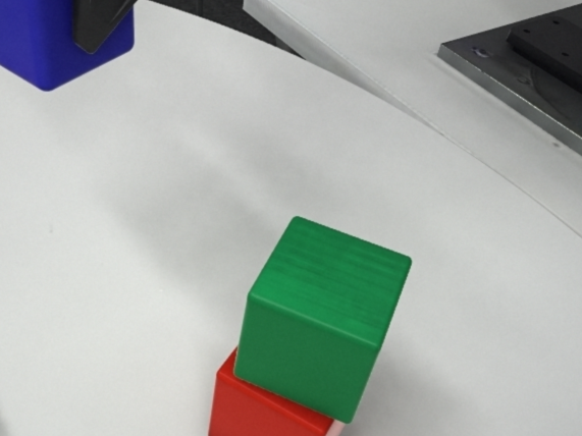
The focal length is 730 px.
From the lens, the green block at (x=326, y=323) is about 9.9 inches away.
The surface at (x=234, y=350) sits 11.7 inches from the camera.
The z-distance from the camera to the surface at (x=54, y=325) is 13.9 inches.
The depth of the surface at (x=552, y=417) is 14.3 inches.
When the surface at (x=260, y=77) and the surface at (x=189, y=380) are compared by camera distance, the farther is the surface at (x=260, y=77).
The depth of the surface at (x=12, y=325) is 13.7 inches.
